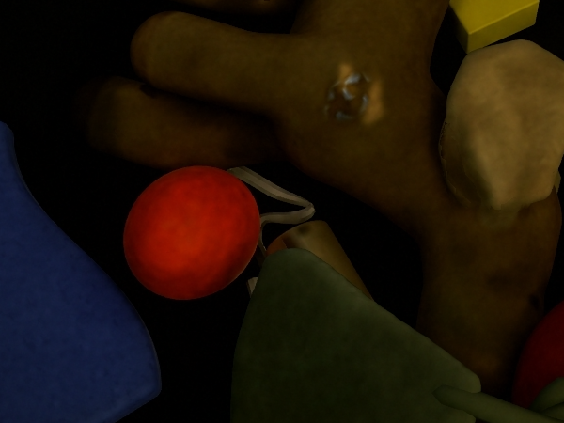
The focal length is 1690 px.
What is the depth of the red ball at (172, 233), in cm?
54.7
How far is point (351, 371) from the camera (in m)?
0.489
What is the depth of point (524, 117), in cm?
52.9
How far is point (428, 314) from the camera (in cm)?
52.5
